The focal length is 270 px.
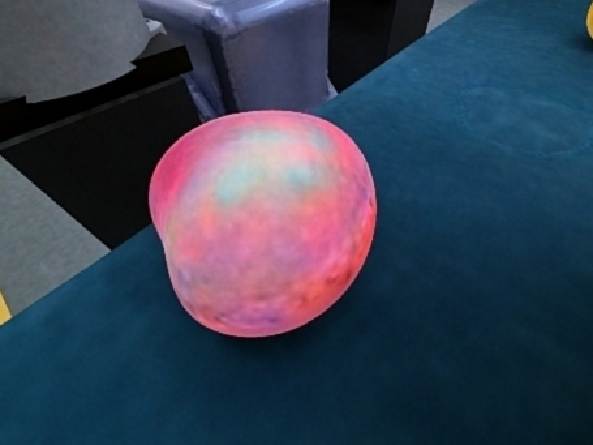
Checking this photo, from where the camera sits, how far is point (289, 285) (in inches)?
2.62

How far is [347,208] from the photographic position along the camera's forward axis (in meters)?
0.07

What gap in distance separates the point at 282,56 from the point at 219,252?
1.219ft

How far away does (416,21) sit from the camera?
0.46 metres

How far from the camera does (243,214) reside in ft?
0.21

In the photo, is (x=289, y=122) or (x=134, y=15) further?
(x=134, y=15)

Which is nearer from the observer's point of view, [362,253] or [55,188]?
[362,253]

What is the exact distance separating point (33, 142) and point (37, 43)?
0.217 feet

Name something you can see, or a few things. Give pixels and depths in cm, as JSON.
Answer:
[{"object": "pink peach", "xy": [232, 225], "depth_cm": 6.3}]

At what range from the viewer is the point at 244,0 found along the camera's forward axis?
29.7cm

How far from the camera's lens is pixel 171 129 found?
0.27 metres

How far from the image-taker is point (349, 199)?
0.237 feet

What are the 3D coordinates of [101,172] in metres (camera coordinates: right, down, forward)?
(-0.168, -0.043, 0.251)

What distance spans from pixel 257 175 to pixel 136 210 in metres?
0.28

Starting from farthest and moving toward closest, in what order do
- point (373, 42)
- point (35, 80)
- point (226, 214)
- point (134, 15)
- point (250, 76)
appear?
1. point (373, 42)
2. point (250, 76)
3. point (134, 15)
4. point (35, 80)
5. point (226, 214)

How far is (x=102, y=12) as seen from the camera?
0.20 metres

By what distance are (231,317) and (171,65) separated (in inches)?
10.12

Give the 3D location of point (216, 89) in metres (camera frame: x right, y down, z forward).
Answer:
(-0.100, -0.172, 0.353)
